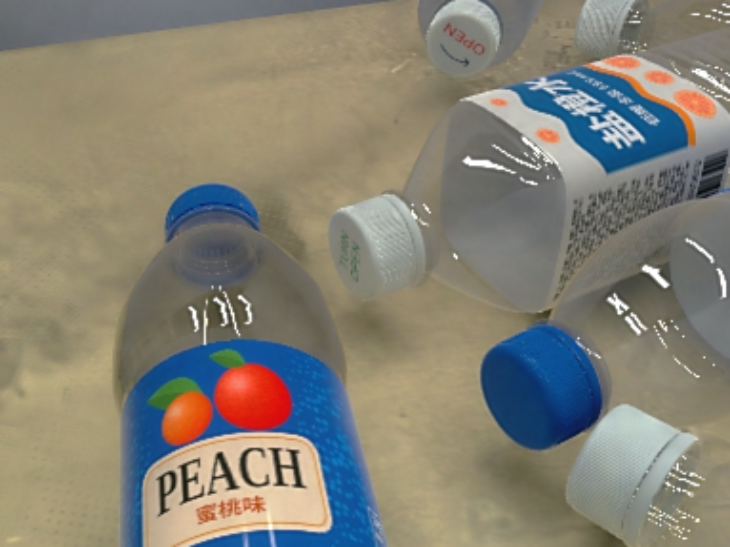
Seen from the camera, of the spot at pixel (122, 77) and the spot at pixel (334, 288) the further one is the spot at pixel (122, 77).
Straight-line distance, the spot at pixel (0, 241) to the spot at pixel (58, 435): 10.4 centimetres.
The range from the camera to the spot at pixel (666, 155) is 30.3 centimetres.
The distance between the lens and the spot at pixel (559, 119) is 30.3 centimetres.
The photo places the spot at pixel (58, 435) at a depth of 27.3 centimetres.
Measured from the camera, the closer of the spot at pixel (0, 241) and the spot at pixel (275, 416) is the spot at pixel (275, 416).
